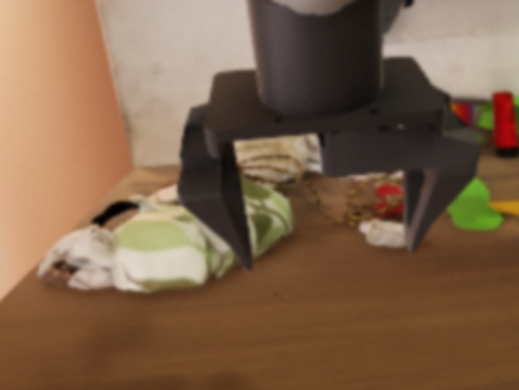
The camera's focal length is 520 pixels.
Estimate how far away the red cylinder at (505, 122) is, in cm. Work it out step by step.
Physical span ≈ 11.9 cm
Edges: (505, 92), (505, 157)
Span in pixels = 157 − 92 = 65 px
Distance = focal length × physical span / span in pixels = 520 × 11.9 / 65 = 95.2 cm
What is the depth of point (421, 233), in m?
0.275
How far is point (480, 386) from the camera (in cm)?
40.3
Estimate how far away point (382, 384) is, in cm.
40.8
